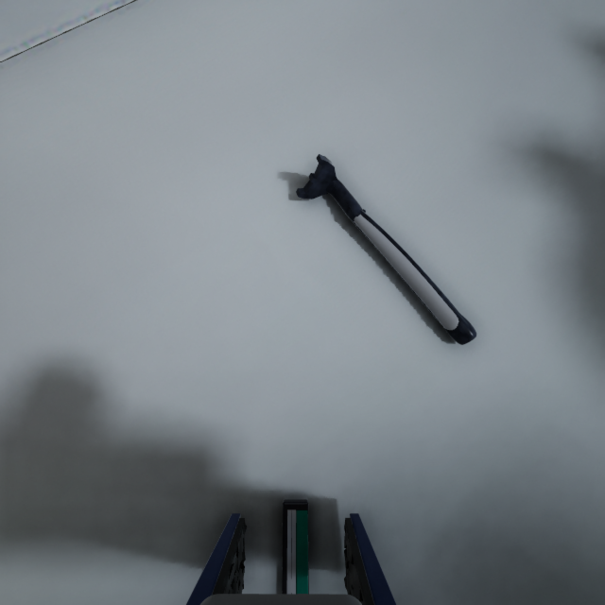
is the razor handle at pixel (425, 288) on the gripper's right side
Yes
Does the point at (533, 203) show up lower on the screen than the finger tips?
No
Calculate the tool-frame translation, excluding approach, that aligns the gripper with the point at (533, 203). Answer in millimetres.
right: 129, then up: 157
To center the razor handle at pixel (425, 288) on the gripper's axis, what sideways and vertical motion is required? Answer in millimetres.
right: 62, then up: 108
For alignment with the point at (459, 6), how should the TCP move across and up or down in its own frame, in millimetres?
right: 105, then up: 299
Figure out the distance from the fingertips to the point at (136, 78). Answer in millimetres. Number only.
262
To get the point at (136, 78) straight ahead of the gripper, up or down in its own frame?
up
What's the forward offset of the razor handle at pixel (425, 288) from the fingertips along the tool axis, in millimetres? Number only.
9
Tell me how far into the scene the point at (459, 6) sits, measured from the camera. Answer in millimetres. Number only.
197
